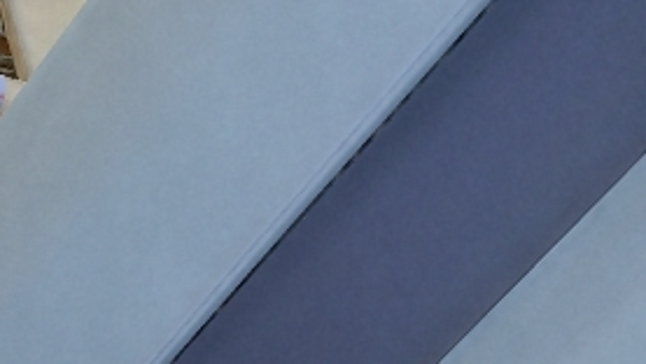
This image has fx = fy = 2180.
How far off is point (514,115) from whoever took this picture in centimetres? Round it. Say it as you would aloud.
forty-five centimetres
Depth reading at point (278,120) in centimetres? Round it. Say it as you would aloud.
forty-six centimetres
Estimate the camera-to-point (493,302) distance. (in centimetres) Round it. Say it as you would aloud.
forty-eight centimetres
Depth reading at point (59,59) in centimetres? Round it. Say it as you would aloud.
forty-nine centimetres
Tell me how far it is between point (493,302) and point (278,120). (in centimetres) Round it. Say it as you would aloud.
six centimetres
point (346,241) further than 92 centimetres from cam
nope
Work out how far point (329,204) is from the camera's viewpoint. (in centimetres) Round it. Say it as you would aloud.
forty-eight centimetres
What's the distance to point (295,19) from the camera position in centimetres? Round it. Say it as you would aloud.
forty-six centimetres
